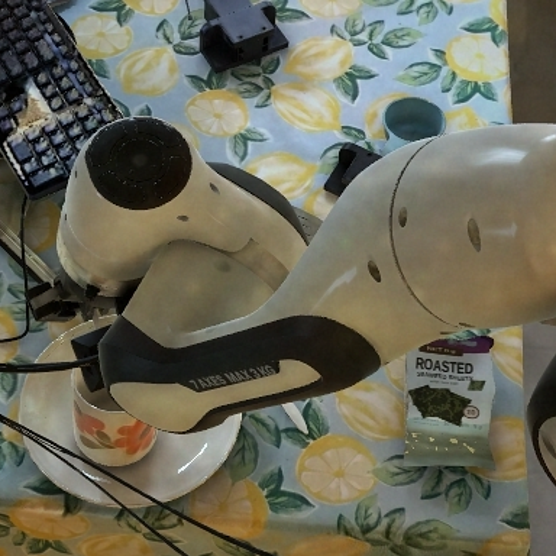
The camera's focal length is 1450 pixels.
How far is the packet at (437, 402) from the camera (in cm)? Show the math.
Physical size ≈ 8.3 cm
Opposite edges: (405, 402), (492, 402)
Size in the image = 492 − 405 = 87 px
Depth = focal length × physical size / size in the image = 1450 × 8.3 / 87 = 138.3 cm
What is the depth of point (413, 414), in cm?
140.5
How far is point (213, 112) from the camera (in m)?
1.675
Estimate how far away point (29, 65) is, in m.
1.578
